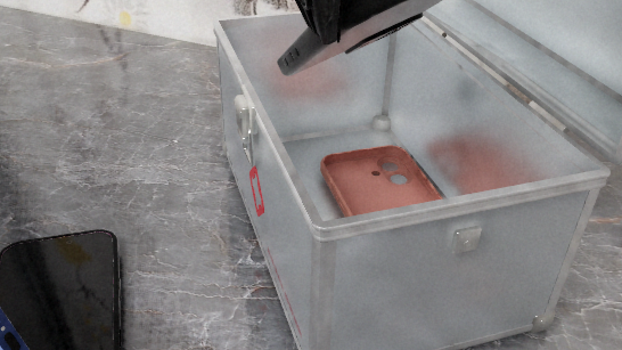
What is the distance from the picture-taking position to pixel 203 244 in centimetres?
42.0

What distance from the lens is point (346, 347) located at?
0.311 meters

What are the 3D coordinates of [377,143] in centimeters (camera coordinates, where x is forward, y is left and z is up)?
(52.5, -5.9, 2.8)

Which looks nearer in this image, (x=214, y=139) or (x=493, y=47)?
(x=493, y=47)

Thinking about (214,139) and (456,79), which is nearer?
(456,79)

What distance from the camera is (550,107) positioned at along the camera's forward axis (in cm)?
33.5

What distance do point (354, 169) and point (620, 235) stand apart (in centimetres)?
20.4

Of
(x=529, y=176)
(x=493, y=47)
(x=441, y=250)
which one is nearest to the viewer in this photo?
(x=441, y=250)

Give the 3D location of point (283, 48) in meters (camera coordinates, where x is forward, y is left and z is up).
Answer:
(0.476, 0.022, 0.101)

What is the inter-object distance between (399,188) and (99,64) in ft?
1.242

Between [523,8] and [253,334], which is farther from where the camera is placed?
[523,8]

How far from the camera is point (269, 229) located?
37.2cm

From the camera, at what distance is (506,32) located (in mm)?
417

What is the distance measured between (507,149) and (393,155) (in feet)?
0.462

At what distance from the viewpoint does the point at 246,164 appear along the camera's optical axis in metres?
0.416

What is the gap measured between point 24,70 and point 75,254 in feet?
1.094

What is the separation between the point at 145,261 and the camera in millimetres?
405

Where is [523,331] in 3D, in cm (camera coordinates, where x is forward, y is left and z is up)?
(35.4, -12.7, -9.3)

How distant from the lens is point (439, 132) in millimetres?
453

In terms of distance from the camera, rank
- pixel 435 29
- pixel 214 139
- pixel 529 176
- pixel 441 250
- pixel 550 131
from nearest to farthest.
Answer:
pixel 441 250 < pixel 550 131 < pixel 529 176 < pixel 435 29 < pixel 214 139

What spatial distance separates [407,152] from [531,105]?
152 millimetres

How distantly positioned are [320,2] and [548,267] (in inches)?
8.82

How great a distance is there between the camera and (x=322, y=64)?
49.6 cm
